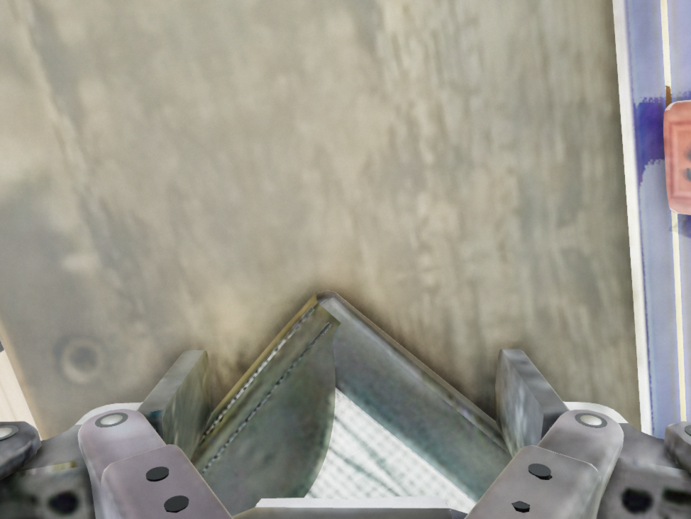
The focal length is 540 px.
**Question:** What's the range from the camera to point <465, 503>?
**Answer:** roughly 14.1 cm

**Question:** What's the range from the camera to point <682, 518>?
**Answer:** roughly 9.6 cm

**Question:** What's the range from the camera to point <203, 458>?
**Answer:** roughly 14.2 cm

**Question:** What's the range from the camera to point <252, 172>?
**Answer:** roughly 14.5 cm

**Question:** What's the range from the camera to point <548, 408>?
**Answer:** roughly 11.2 cm

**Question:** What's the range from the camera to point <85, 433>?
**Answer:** roughly 10.0 cm

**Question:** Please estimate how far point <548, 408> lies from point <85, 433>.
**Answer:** roughly 9.2 cm

